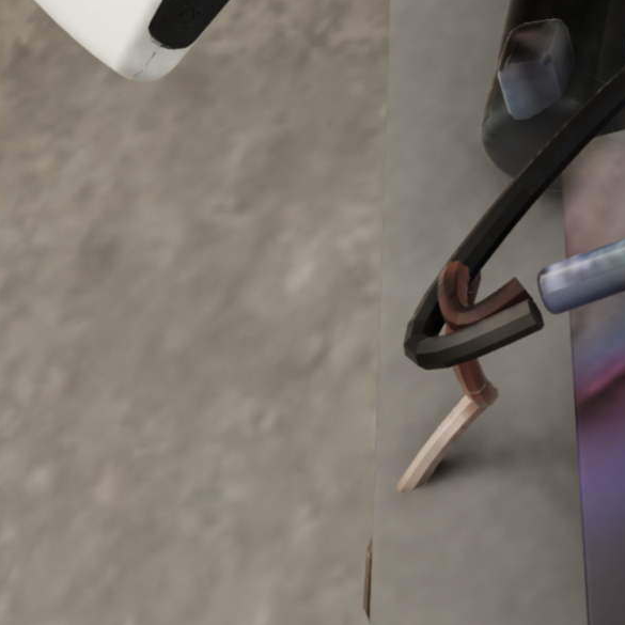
[INFO] the spot at (253, 359) distance from viewpoint: 1.9 m
[INFO] range the spot at (572, 133) to the spot at (178, 44): 0.1 m
[INFO] the spot at (522, 558) distance from lens: 0.6 m
[INFO] range to the spot at (151, 553): 1.9 m
[INFO] sensor-to-spot at (134, 389) distance: 2.0 m
[INFO] distance camera to the spot at (178, 44): 0.6 m
[INFO] camera distance difference the spot at (303, 197) vs the spot at (572, 133): 1.5 m
